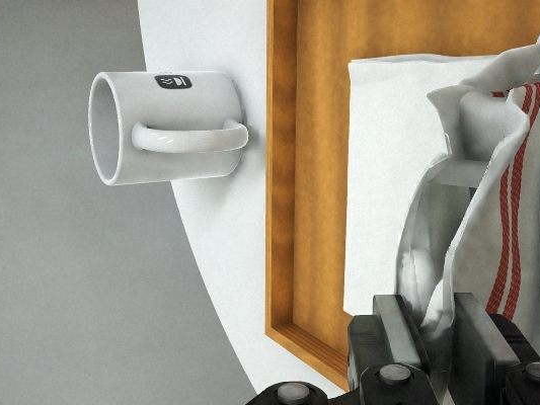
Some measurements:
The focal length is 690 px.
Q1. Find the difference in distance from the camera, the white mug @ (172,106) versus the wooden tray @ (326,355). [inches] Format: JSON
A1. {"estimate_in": 2.8}

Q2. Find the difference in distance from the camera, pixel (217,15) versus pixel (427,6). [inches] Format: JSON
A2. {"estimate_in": 8.4}

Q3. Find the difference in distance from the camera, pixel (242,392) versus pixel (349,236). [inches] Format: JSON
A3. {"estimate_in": 17.3}

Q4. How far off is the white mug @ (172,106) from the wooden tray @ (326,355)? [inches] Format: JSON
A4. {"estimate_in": 7.9}

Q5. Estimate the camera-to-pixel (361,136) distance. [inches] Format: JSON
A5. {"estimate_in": 14.4}

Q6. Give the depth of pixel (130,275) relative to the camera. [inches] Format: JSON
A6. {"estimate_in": 35.1}

